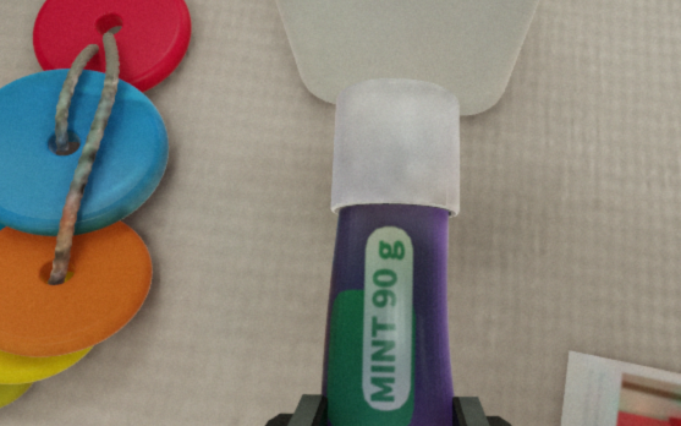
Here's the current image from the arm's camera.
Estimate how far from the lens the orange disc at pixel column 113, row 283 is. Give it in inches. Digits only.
12.9
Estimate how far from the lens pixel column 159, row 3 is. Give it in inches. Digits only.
15.9
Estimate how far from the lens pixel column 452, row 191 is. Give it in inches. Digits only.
5.8
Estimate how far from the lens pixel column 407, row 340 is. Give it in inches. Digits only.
5.5
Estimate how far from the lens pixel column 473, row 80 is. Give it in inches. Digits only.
12.8
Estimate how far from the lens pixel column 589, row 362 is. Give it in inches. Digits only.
12.2
